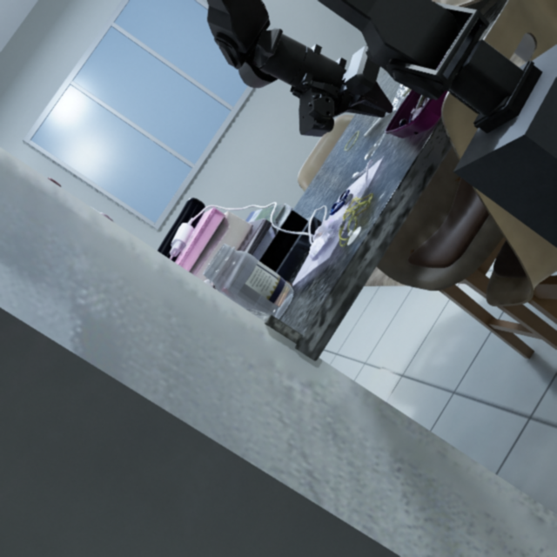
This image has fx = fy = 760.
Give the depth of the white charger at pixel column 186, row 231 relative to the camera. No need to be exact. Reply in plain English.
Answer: Looking through the camera, the white charger at pixel column 186, row 231 is about 1.4 meters away.
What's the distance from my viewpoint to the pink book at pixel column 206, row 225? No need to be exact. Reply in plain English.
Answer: The distance from the camera to the pink book at pixel column 206, row 225 is 1.3 meters.
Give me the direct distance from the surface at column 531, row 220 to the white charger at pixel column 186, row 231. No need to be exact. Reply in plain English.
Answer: Measured point to point, the surface at column 531, row 220 and the white charger at pixel column 186, row 231 are 0.7 meters apart.
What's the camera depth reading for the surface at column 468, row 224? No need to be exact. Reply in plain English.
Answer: From the viewpoint of this photo, the surface at column 468, row 224 is 1.7 meters away.
